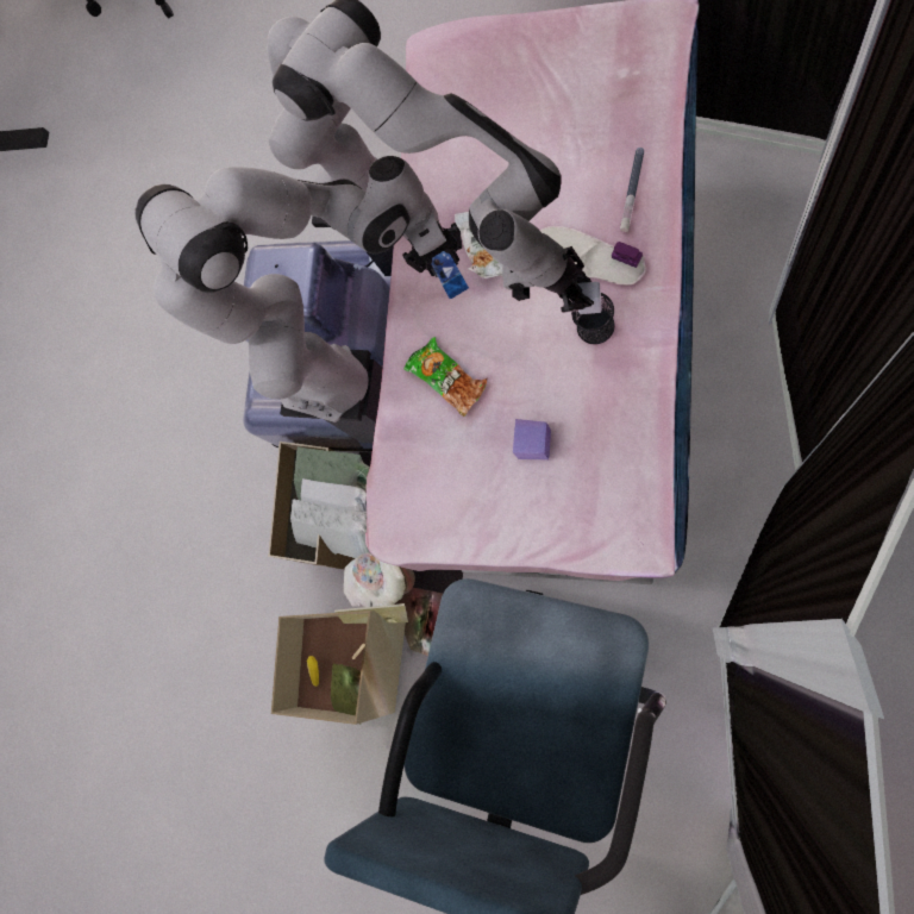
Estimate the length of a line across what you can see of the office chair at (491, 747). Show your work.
Actual size ≈ 54.2 cm
Edges: (398, 714), (640, 801)
Size in pixels = √((640 - 398)² + (801 - 714)²) = 257 px
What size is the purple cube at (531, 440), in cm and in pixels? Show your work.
Actual size ≈ 8.7 cm
Edges: (530, 459), (533, 420)
Size in pixels = √((533 - 530)² + (459 - 420)²) = 39 px
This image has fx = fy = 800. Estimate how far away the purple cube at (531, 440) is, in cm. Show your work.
Distance = focal length × actual size / size in pixels = 800 × 8.7 / 39 = 178.5 cm
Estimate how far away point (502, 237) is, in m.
1.36
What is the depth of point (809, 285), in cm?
185.7
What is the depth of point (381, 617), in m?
2.32
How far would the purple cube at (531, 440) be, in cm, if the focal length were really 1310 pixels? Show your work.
Distance = focal length × actual size / size in pixels = 1310 × 8.7 / 39 = 292.2 cm
